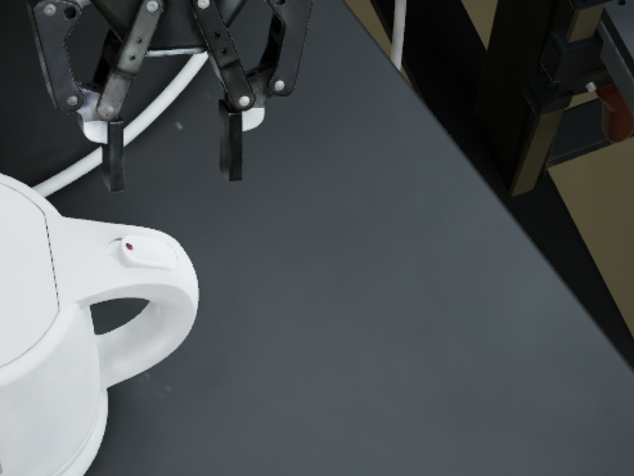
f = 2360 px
**Question:** Say the depth of point (225, 170). Use centimeters. Leave out the unit.
**Answer:** 119

**Question:** What is the depth value of the extension cord cable at (171, 93) in centimeters? Leave out the unit.
**Answer:** 138

**Question:** How far is point (314, 346) from me, looking through this camera in centimeters? Leave out the unit.
**Answer:** 133

**Question:** Depth reading at point (439, 205) in centimeters? Leave out the unit.
**Answer:** 137

